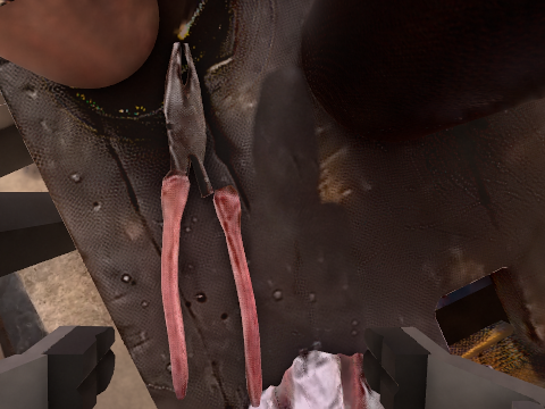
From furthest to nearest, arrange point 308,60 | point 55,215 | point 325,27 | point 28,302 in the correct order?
point 28,302
point 55,215
point 308,60
point 325,27

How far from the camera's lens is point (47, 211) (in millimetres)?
666

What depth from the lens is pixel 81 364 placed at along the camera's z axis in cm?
6.3

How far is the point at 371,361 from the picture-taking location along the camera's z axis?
0.086 metres

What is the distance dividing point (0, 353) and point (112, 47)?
1230 millimetres

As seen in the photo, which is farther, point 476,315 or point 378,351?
point 476,315

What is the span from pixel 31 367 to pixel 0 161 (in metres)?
0.299

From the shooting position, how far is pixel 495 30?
0.087 metres

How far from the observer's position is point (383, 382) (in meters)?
0.078

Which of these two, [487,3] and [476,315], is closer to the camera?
[487,3]

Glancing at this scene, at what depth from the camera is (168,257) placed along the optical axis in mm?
164

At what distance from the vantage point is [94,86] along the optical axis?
0.169m

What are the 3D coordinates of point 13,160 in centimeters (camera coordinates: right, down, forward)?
(-26.9, -4.5, 25.8)

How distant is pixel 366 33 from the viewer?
4.76 inches

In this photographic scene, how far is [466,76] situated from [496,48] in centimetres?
1.6

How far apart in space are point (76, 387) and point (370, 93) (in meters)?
0.166

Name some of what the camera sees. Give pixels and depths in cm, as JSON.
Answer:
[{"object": "red handled pliers", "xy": [178, 110], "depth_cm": 16.9}]

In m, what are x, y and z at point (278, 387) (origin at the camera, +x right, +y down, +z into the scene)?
(0.003, 0.131, 0.196)
